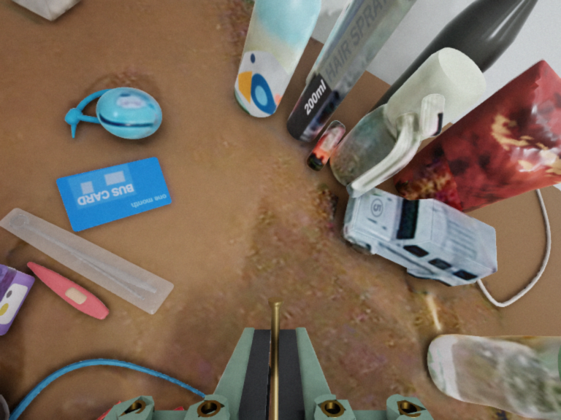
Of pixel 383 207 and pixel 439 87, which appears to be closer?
pixel 439 87

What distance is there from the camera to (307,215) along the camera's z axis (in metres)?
0.333

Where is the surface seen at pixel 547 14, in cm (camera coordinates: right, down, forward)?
(33.6, -24.7, 35.5)

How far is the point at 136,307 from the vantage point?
0.243 metres

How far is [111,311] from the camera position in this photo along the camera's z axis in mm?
236

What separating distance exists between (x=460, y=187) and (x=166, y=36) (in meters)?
0.406

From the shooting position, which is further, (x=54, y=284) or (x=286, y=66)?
(x=286, y=66)

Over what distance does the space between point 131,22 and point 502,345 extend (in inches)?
20.79

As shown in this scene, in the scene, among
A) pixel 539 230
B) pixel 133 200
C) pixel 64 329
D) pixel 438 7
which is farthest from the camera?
pixel 539 230

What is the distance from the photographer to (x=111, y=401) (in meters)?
0.215

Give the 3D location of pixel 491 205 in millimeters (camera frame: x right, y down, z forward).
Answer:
(337, -8, 451)

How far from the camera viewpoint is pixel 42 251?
0.235m

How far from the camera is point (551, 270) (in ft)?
1.445

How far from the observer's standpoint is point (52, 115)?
10.97 inches

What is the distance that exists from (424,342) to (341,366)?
0.111 metres

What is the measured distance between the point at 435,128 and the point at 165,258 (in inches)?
9.99

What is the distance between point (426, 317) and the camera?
0.335 m
